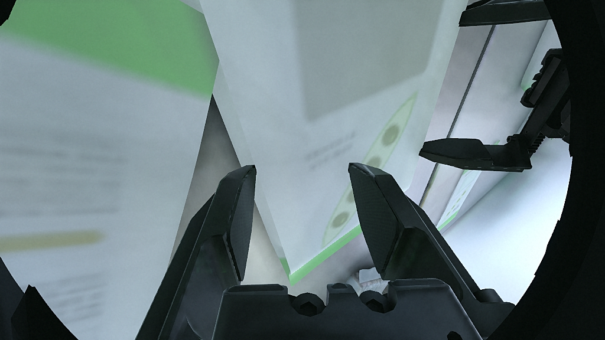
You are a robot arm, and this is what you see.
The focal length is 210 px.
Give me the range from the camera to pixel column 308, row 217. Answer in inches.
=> Around 5.0 in.
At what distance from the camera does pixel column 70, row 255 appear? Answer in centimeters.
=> Around 6.6 cm.
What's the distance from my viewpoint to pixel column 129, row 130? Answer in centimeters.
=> Around 6.0 cm.
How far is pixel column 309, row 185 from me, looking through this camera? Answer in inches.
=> Around 4.4 in.
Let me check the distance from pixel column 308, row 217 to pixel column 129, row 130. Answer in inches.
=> Around 3.7 in.
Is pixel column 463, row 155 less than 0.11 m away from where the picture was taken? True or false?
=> False.
